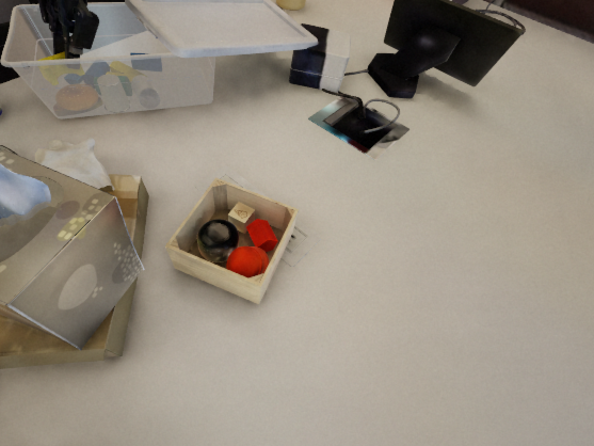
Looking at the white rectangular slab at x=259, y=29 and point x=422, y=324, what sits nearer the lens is point x=422, y=324.
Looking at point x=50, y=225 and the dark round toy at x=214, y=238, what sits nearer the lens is point x=50, y=225.
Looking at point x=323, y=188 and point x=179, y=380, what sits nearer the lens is point x=179, y=380.
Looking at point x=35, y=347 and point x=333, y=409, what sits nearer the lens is point x=35, y=347.
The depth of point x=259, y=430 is 297 mm.
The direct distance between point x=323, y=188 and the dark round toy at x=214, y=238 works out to 232 mm.
